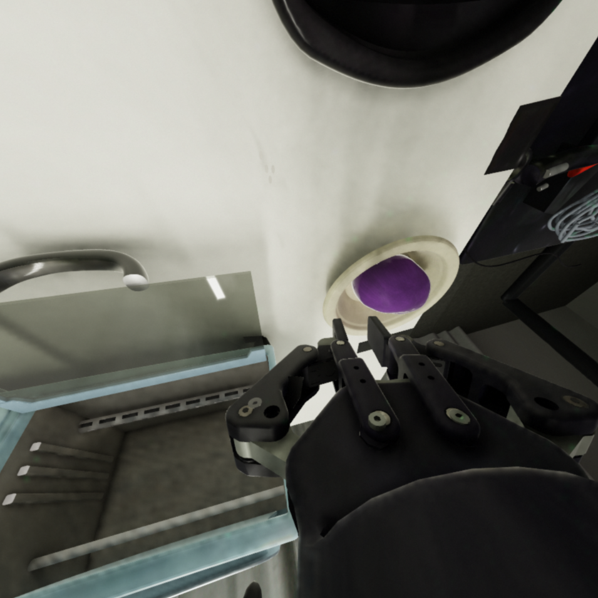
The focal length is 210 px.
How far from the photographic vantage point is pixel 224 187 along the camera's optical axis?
0.156 m

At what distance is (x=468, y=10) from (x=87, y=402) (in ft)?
1.523

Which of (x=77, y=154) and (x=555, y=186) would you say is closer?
(x=77, y=154)

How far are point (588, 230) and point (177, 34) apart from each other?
0.520m

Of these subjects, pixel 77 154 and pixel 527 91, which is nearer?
pixel 77 154

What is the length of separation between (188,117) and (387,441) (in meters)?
0.185

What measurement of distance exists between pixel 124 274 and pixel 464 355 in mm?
202

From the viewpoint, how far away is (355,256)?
0.232m

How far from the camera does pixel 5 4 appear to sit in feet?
0.300

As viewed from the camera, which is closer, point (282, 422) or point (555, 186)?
point (282, 422)

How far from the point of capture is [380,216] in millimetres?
201

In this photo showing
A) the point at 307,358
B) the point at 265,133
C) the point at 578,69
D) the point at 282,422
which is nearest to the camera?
the point at 282,422

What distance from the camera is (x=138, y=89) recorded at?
0.114 metres

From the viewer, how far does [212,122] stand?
129 millimetres

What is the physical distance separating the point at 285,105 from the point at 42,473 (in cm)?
40.7

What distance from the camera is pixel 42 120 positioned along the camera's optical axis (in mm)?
116

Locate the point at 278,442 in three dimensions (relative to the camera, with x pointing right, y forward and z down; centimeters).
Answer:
(-0.7, 7.3, 5.1)

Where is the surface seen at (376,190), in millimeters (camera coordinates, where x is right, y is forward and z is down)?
(68, 181, -93)

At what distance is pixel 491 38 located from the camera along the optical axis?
0.107 metres

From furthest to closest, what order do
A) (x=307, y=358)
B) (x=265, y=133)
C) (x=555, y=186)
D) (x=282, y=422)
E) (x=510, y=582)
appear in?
(x=555, y=186) > (x=265, y=133) > (x=307, y=358) > (x=282, y=422) > (x=510, y=582)

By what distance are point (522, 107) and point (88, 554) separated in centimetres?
63.9

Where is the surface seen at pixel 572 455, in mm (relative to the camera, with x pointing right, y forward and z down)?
(92, 66, 52)

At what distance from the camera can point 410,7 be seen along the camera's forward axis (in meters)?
0.099
